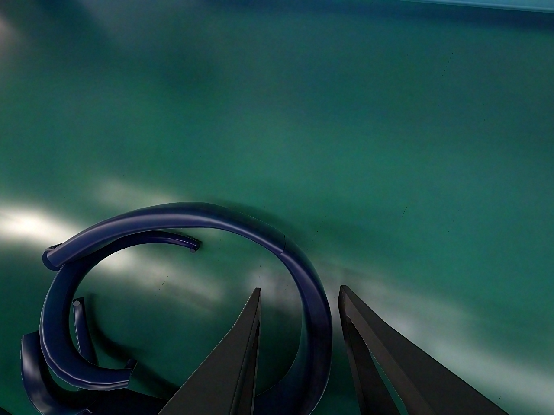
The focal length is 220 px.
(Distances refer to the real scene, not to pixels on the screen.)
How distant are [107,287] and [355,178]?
8.45 inches

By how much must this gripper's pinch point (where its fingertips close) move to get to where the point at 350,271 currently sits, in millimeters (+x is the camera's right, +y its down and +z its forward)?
(39, -4, 31)

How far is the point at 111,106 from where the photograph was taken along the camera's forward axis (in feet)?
0.708

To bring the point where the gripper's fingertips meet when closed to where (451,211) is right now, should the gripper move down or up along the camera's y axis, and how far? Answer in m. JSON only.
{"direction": "up", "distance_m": 0.046}

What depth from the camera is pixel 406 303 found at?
0.474 ft

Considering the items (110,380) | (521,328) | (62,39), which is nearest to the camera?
(110,380)

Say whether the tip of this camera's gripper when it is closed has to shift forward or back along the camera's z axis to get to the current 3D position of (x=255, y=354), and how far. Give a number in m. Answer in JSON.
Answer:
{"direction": "back", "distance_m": 0.020}

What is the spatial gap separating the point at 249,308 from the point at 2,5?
0.479m

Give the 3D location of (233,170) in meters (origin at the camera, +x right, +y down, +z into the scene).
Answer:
(-0.036, -0.031, 0.182)

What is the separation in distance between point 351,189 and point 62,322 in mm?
174

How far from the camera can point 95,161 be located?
20.5 centimetres

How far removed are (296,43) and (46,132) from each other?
0.261 metres

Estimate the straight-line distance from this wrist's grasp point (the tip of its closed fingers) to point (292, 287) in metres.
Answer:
0.036

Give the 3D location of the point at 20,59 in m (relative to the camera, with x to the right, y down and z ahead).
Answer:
(-0.290, -0.168, 0.250)

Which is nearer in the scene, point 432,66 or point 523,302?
point 523,302

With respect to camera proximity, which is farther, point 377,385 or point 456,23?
point 456,23

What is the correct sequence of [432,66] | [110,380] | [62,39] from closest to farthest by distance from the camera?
[110,380] → [432,66] → [62,39]

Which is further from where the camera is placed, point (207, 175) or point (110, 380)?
point (207, 175)

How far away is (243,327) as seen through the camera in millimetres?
86

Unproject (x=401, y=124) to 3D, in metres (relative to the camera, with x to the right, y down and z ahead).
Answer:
(0.096, -0.064, 0.169)

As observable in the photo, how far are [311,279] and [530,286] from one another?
145mm

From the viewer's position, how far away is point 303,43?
0.197 meters

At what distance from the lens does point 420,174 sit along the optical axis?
15.9 cm

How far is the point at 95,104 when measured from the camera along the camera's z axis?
0.219 metres

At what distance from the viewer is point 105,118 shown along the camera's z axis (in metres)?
0.214

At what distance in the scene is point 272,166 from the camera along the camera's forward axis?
178 mm

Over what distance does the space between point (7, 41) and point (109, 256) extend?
0.306 meters
